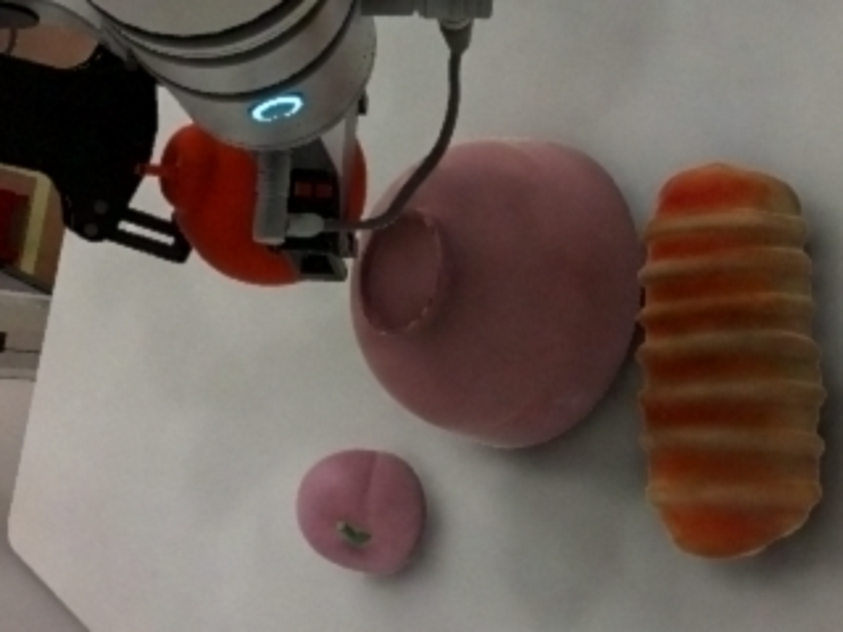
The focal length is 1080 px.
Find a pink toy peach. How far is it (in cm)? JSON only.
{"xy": [375, 499], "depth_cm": 53.1}
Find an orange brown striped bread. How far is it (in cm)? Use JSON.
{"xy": [720, 254], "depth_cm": 38.6}
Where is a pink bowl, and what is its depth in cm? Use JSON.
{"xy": [554, 290], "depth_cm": 44.3}
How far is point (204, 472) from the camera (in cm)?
71.7
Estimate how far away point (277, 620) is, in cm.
63.4
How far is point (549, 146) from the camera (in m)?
0.490
